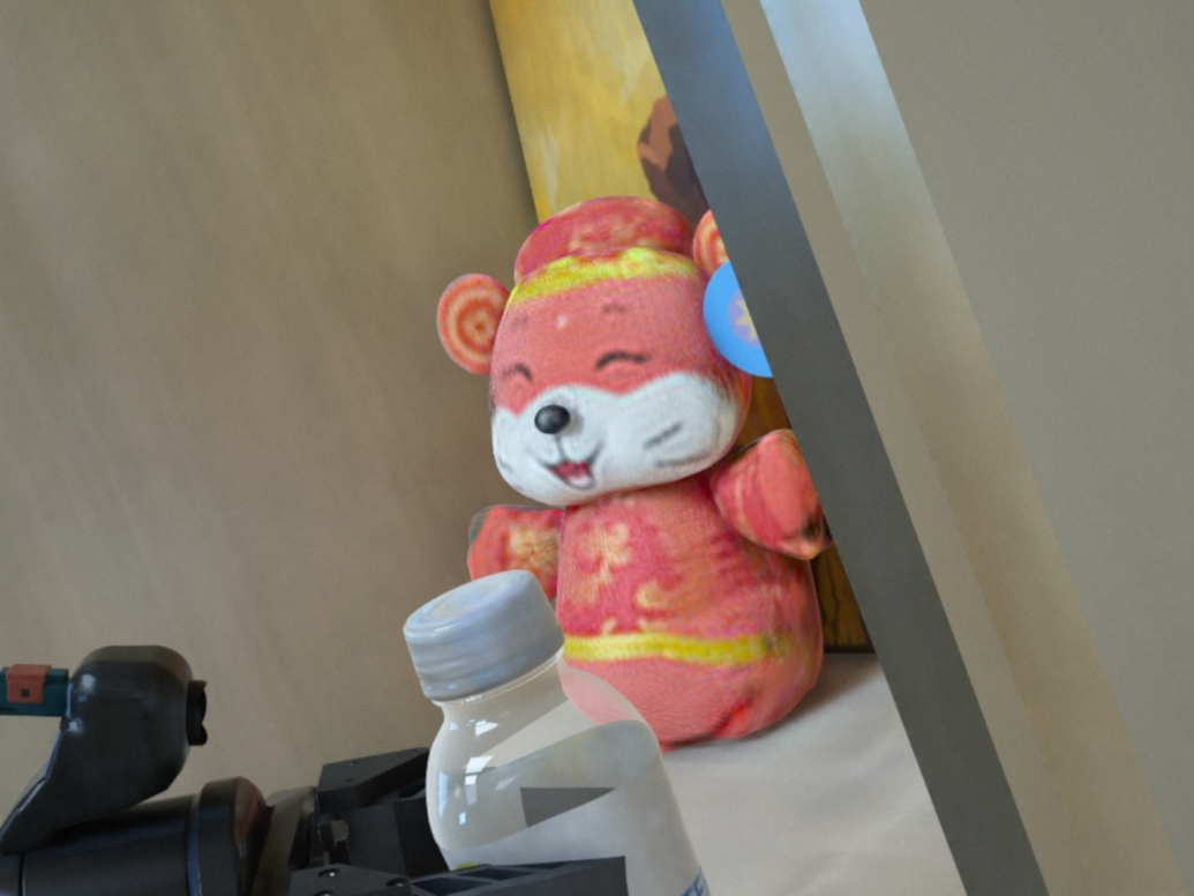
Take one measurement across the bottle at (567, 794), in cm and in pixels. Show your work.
Real size ≈ 6.4 cm
Opposite edges: (437, 842), (664, 760)
Size in pixels = √((664 − 437)² + (842 − 760)²) = 241 px
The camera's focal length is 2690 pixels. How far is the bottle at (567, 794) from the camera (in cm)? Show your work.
Depth = focal length × real size ÷ size in pixels = 2690 × 6.4 ÷ 241 = 71.4 cm
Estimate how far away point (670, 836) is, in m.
0.722
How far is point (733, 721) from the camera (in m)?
1.095
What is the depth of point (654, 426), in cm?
108.1
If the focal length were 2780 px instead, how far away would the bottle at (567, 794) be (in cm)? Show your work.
Depth = focal length × real size ÷ size in pixels = 2780 × 6.4 ÷ 241 = 73.8 cm
